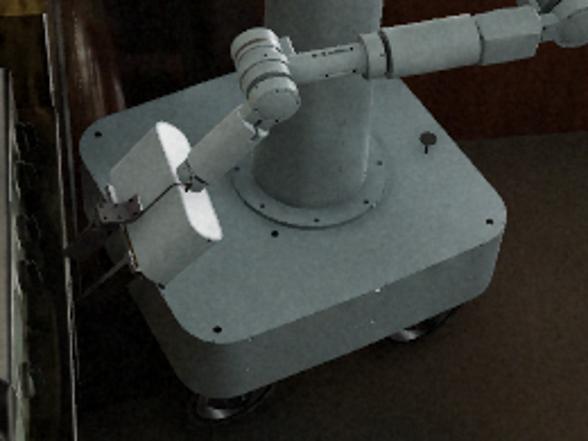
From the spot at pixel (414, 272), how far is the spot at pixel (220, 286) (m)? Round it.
Roughly 0.3 m in a straight line.
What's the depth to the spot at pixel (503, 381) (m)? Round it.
About 2.4 m from the camera.
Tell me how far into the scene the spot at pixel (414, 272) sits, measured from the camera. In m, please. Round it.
2.1 m.
